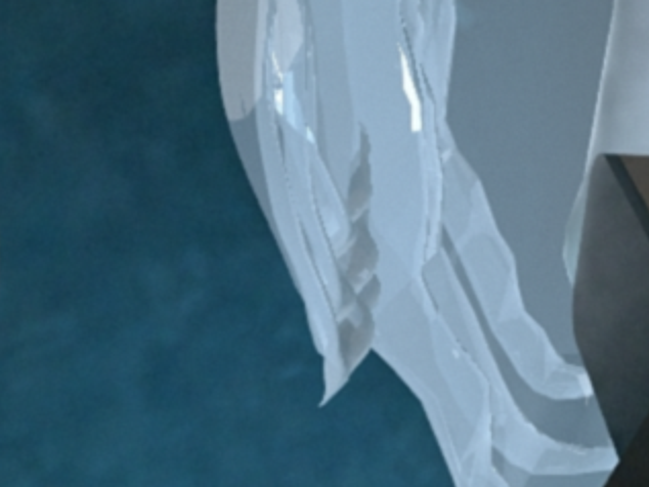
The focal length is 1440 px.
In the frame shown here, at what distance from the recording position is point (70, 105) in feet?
0.93

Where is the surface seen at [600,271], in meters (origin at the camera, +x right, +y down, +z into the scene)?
(0.028, 0.003, 0.148)

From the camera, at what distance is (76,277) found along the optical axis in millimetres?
297

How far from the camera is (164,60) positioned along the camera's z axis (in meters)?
0.29

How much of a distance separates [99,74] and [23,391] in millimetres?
68

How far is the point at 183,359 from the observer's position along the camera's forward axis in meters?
0.32

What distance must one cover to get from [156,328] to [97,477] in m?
0.04

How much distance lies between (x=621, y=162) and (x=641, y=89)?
16.9cm

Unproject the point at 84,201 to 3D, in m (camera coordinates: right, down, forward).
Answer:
(-0.048, -0.008, 0.291)

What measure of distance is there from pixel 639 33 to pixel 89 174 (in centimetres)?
11.9

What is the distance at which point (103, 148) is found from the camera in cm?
29.0

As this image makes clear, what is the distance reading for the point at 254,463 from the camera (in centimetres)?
34.0

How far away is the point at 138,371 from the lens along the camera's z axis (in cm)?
31.3

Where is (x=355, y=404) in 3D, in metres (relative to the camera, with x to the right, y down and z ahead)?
(0.007, 0.039, 0.350)

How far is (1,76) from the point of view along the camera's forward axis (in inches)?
10.74

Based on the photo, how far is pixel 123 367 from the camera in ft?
1.02

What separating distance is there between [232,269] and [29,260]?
4.7cm

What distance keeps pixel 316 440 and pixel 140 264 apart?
0.07 meters
